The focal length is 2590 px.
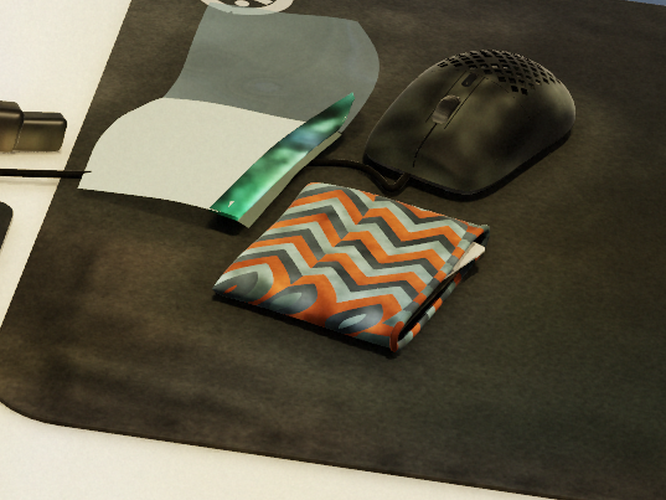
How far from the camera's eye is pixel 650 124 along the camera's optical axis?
1.184 metres

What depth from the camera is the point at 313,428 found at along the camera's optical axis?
93.2cm

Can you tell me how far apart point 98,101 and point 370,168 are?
12.8 cm

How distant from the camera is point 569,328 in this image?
101.6cm

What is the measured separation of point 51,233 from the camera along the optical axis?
1.033 meters

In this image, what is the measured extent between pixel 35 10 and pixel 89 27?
1.18 inches

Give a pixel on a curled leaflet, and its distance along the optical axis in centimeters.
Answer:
(223, 154), 108.9 centimeters

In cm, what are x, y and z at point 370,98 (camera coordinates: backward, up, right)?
(-117.4, 6.9, 1.7)

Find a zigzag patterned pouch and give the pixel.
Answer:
(417,262)

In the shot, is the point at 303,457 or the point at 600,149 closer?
the point at 303,457

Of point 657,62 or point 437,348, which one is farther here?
point 657,62

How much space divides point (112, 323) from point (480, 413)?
0.472 feet

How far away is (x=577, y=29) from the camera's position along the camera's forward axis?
1268mm

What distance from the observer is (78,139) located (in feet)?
3.629

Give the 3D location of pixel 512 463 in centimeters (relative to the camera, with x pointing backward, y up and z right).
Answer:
(-92.8, -7.6, 6.4)

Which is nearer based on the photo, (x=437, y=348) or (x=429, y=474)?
(x=429, y=474)

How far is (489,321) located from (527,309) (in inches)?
0.80

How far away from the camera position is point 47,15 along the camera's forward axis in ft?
3.997

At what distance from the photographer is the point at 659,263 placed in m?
1.070
